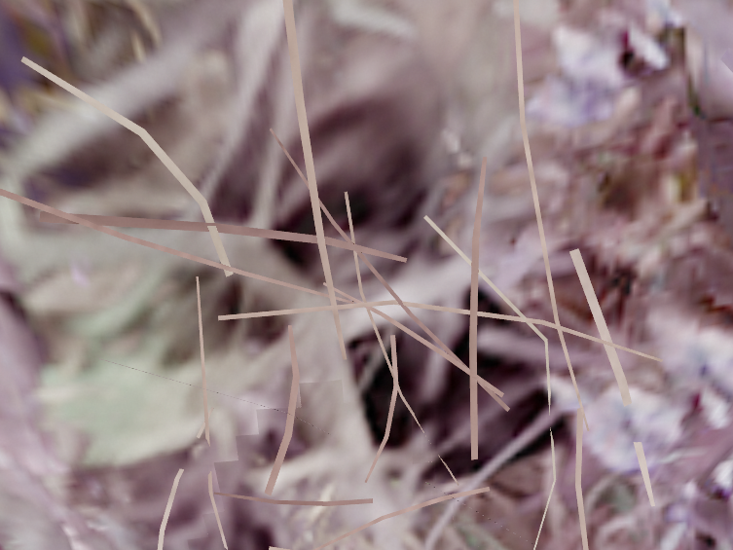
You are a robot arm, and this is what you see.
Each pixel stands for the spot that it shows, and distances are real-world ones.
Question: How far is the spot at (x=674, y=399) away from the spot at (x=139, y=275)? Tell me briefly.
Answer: ~0.127m

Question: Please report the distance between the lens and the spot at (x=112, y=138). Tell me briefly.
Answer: Its depth is about 0.134m.

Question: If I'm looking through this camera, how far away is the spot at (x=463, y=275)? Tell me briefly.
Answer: Close to 0.162m.

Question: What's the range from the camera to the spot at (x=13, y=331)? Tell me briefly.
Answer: Estimated at 0.137m.

